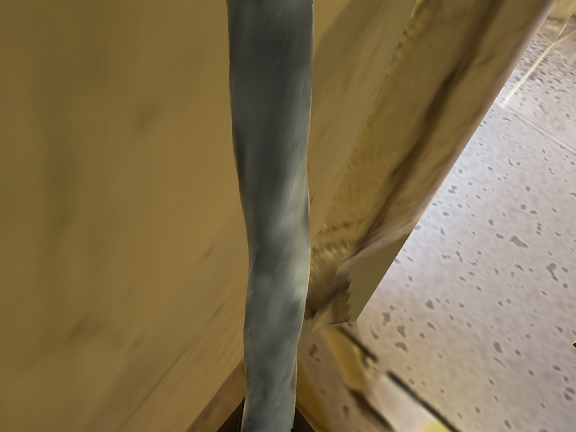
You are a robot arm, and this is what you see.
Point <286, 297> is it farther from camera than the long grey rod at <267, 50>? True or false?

True

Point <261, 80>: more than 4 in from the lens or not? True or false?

False

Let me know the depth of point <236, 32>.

I'd estimate 79 mm.

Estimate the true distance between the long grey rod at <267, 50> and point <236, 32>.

roughly 5 mm

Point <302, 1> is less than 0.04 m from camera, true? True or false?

False

